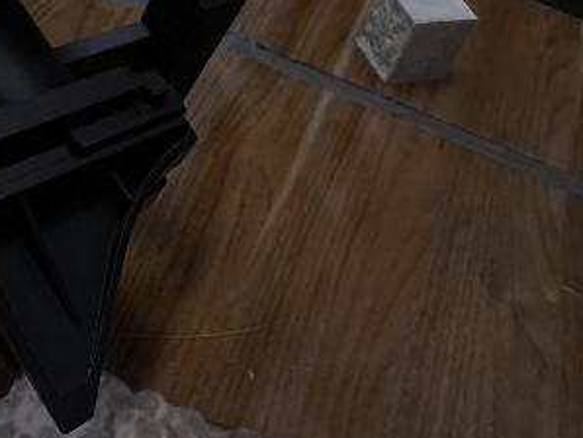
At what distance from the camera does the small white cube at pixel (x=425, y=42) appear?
55.1 cm.
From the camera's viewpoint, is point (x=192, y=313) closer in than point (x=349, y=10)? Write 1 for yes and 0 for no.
1
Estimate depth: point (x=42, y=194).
26.0 cm.
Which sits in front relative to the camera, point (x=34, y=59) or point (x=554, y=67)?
Point (x=34, y=59).
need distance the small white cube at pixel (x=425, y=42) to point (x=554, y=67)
14.8 cm.
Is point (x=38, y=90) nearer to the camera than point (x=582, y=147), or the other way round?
Point (x=38, y=90).
